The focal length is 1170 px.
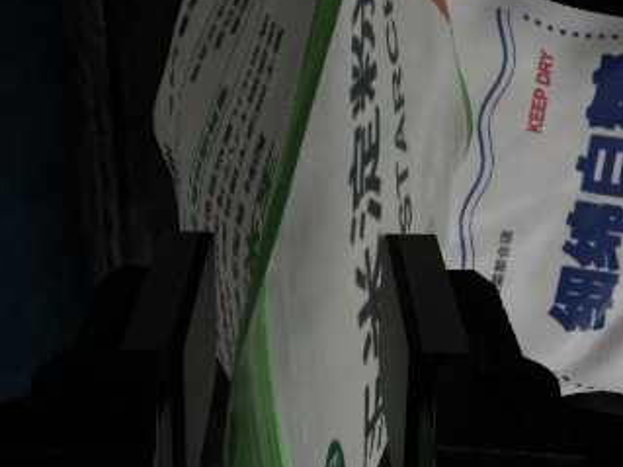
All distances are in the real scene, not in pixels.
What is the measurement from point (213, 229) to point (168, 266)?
0.155 ft

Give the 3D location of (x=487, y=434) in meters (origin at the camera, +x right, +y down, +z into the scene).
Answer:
(0.016, 0.018, 0.106)

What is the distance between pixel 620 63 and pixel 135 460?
289 millimetres

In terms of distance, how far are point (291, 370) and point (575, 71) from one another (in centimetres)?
22.2

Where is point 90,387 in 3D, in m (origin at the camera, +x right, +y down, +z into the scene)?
(-0.021, 0.015, 0.112)

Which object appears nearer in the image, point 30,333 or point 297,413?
point 297,413

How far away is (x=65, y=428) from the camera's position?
0.346 feet

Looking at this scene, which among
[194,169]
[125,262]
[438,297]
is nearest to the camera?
[438,297]

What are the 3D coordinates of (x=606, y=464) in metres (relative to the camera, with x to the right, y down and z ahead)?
(0.028, 0.022, 0.111)

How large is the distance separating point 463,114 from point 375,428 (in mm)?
72

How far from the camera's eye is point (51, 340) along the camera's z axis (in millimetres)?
365

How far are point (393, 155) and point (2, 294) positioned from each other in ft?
0.642

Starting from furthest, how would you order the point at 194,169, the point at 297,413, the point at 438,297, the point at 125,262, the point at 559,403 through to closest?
the point at 125,262, the point at 194,169, the point at 297,413, the point at 438,297, the point at 559,403

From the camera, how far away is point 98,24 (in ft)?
1.045

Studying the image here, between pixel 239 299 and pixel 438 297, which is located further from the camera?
pixel 239 299

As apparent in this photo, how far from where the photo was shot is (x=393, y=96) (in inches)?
7.60

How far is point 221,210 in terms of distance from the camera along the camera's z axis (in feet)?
0.604

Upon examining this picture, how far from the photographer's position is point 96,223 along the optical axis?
0.322 m

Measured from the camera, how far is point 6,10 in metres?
0.329

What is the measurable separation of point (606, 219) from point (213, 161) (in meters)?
0.199

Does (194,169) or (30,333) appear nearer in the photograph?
(194,169)

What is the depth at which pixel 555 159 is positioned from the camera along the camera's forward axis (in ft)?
1.170

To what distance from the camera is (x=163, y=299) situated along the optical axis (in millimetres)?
133
